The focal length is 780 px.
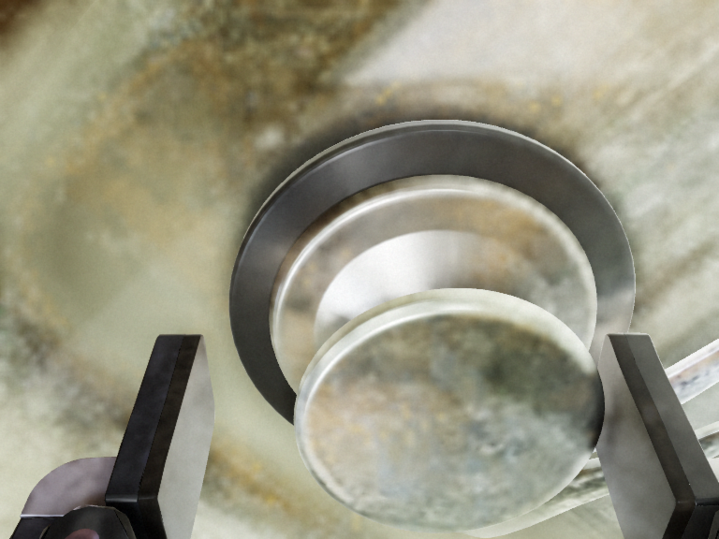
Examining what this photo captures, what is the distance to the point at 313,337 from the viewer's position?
15.3 centimetres

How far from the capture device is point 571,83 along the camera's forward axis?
13.7cm

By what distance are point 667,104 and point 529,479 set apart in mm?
71

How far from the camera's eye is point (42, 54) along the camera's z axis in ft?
0.419

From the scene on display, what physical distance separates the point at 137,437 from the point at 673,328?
11.6 centimetres

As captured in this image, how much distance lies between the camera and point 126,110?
142 mm

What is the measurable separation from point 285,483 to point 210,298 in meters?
0.058

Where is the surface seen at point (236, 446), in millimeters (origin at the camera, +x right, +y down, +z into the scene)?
(-30, 43, 190)

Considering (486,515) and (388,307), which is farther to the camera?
(486,515)

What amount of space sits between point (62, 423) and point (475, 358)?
0.102m

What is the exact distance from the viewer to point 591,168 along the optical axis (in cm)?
14.7

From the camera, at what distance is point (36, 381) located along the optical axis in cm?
17.2

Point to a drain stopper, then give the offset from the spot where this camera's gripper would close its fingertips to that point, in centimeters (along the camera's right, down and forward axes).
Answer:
(362, 303), offset (-0.7, -0.7, 0.0)

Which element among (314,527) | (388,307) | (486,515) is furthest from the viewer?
(314,527)

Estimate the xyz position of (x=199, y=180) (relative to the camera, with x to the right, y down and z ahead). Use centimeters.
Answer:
(-3.1, -1.7, 15.0)

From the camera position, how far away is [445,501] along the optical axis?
13.7 cm

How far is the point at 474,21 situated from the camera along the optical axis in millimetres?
131

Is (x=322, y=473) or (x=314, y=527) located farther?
(x=314, y=527)
